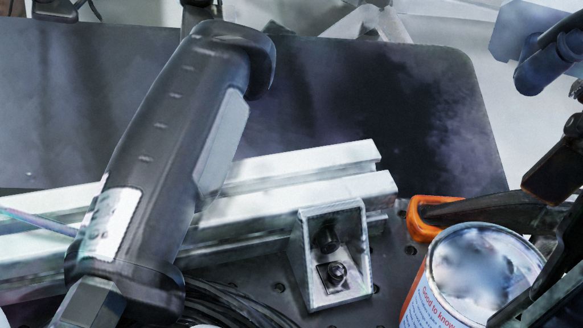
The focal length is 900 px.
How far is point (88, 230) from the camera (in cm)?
38.0
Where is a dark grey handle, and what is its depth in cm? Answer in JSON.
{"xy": [137, 241], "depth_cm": 37.7}
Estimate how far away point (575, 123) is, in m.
0.408
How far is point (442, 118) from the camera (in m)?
0.598
